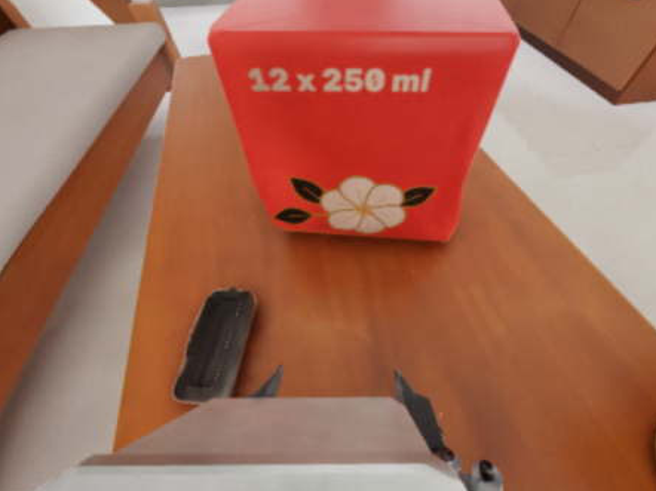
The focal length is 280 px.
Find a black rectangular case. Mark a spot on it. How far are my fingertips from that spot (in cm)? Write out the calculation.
Where the fingertips would meet: at (337, 368), depth ≈ 17.2 cm
Black rectangular case: at (214, 330), depth ≈ 29.5 cm
Forward = object depth - fingertip depth = 29.5 - 17.2 = 12.3 cm
Right of the fingertips ≈ -13.8 cm
Down from the fingertips ≈ 2.4 cm
Straight-line distance = √(forward² + right² + down²) = √(12.3² + (-13.8)² + 2.4²) = 18.6 cm
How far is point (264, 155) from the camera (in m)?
0.273
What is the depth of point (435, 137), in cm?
25.4
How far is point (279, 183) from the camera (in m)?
0.302
